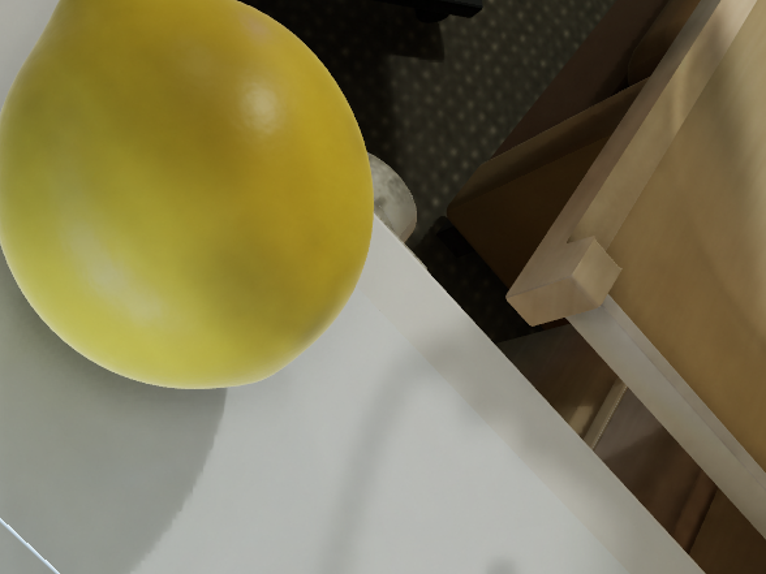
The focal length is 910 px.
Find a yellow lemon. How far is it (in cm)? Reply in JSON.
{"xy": [203, 225], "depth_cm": 13.3}
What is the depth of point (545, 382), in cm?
93.9
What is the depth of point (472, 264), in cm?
124.8
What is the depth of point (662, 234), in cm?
40.6
